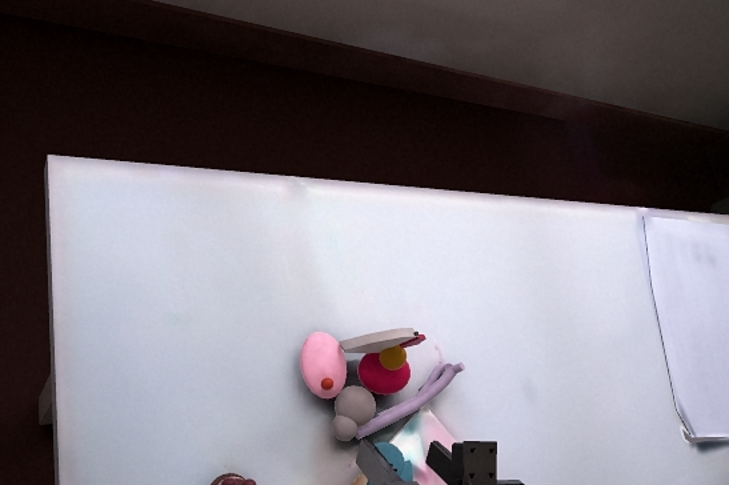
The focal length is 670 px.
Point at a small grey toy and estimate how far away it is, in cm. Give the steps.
Position in the image: (361, 407)
Endpoints: (333, 428), (369, 391)
Apparent size = sqrt((369 - 333)^2 + (428 - 391)^2) = 52 px
Real size ≈ 4.2 cm
Depth = focal length * real size / apparent size = 670 * 4.2 / 52 = 54.1 cm
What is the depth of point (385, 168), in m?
1.645
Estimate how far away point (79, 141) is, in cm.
125.1
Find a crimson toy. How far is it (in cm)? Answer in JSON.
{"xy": [385, 353], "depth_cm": 54.6}
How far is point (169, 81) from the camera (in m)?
1.397
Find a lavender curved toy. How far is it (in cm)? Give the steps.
Position in the image: (389, 415)
Endpoints: (367, 435), (460, 362)
Apparent size = sqrt((460 - 367)^2 + (435 - 362)^2) = 118 px
Real size ≈ 10.3 cm
Depth = focal length * real size / apparent size = 670 * 10.3 / 118 = 58.5 cm
